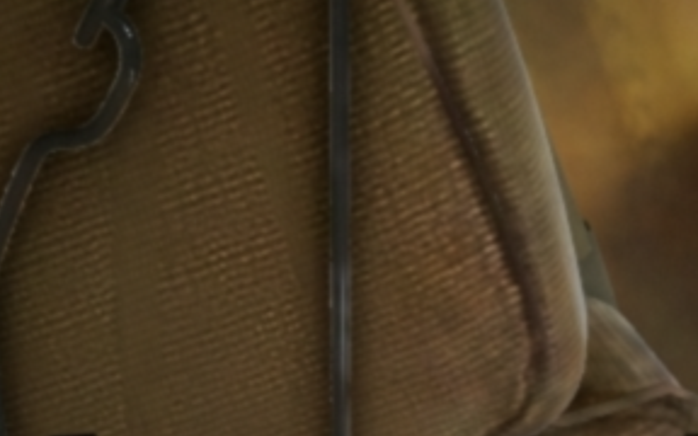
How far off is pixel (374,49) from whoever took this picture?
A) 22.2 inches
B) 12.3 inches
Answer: B
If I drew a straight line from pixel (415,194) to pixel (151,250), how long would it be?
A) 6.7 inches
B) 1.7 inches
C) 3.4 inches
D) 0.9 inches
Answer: C
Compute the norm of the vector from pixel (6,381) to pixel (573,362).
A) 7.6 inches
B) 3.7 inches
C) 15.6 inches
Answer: A
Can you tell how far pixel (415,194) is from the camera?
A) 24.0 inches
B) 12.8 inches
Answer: B
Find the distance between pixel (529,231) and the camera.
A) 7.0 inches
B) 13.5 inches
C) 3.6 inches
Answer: B
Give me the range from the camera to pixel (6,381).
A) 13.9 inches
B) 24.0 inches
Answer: A
